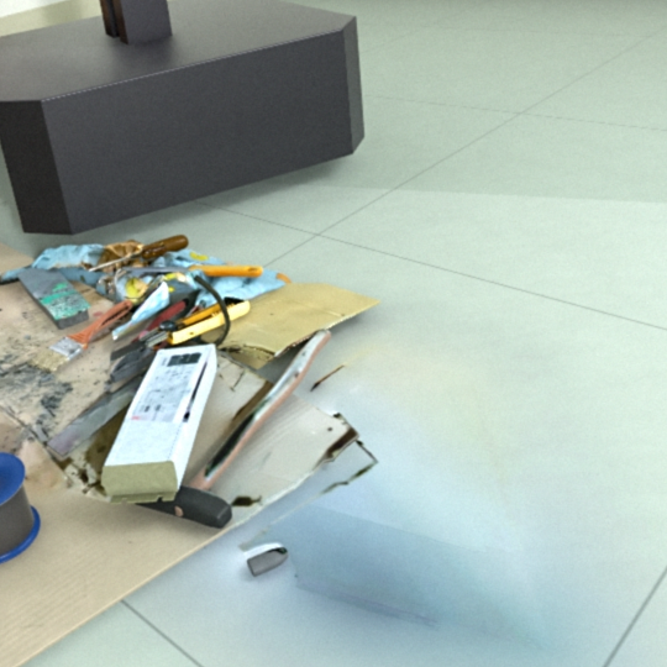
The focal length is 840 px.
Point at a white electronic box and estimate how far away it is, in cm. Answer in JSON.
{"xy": [137, 465], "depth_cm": 71.3}
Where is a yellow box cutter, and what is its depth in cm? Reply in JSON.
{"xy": [203, 324], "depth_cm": 97.0}
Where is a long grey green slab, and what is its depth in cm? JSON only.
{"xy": [62, 297], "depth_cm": 109.4}
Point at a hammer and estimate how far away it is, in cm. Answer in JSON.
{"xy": [189, 504], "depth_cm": 71.1}
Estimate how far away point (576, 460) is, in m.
0.736
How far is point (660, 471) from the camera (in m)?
0.710
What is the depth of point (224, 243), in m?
1.242
